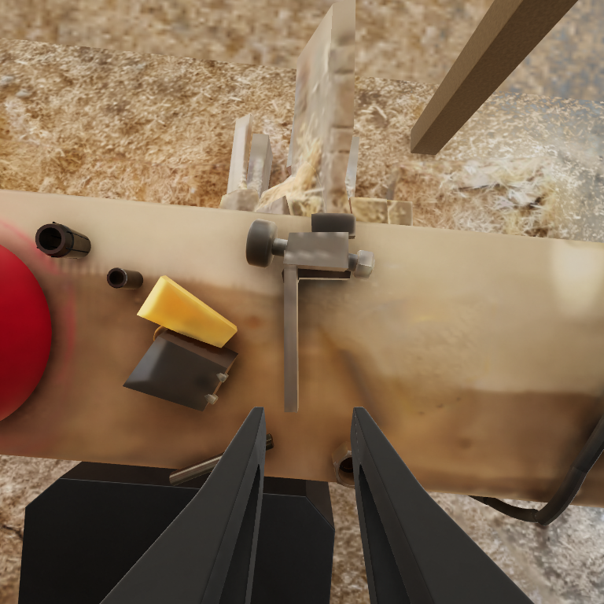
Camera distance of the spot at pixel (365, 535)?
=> Approximately 7.7 centimeters
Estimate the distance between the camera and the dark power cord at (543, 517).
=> Approximately 15.4 centimeters
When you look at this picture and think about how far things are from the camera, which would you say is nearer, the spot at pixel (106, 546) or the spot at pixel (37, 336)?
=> The spot at pixel (37, 336)
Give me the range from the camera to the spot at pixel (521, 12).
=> Approximately 42.2 centimeters
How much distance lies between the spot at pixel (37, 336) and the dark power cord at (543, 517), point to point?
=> Approximately 26.2 centimeters
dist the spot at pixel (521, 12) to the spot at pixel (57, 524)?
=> Approximately 115.2 centimeters
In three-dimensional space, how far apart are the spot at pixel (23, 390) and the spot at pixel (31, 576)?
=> Approximately 77.6 centimeters
